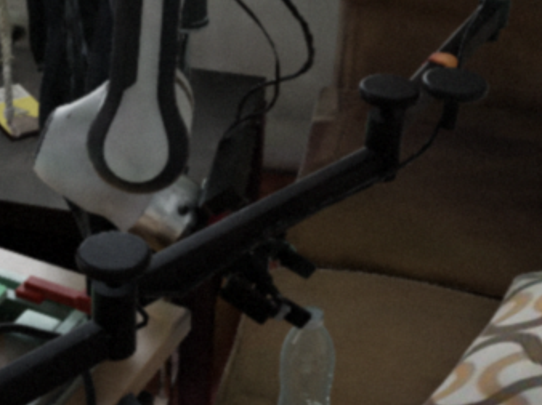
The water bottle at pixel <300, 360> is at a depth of one hundred thirty-two centimetres.
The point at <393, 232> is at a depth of one hundred seventy-seven centimetres.
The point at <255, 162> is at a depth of two hundred thirty centimetres.
